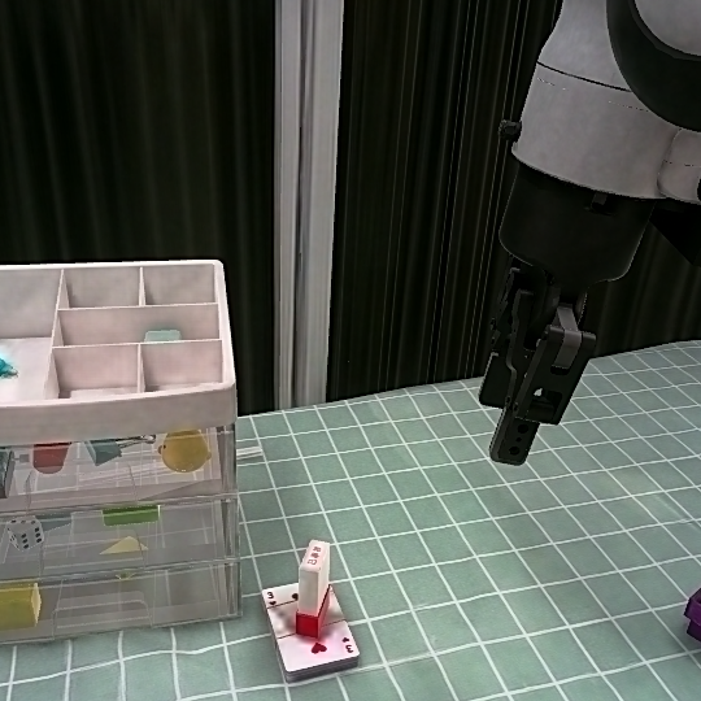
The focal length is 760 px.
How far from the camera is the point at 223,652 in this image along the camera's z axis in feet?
1.83

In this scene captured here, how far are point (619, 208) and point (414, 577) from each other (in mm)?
373

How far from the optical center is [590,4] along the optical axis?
359 millimetres

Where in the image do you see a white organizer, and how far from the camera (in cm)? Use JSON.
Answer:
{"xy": [103, 373], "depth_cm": 52.8}

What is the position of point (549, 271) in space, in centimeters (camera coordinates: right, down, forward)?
(10.6, -4.1, 40.5)

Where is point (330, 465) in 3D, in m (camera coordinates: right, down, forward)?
(-0.021, 0.120, 0.780)

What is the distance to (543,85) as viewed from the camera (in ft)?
1.26

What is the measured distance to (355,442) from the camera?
0.82 m

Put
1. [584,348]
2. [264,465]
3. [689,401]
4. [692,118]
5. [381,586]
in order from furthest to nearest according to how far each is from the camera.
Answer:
1. [689,401]
2. [264,465]
3. [381,586]
4. [584,348]
5. [692,118]

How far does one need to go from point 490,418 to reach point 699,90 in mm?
644

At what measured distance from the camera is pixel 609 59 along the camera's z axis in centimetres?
35.6

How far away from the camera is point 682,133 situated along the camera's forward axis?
366mm

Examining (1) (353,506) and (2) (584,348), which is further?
(1) (353,506)

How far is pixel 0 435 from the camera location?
473 mm

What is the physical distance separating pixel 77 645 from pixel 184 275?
0.29 m

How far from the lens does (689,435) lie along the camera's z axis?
0.86 meters

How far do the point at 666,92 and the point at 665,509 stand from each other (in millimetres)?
568

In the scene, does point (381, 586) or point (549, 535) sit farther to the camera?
point (549, 535)
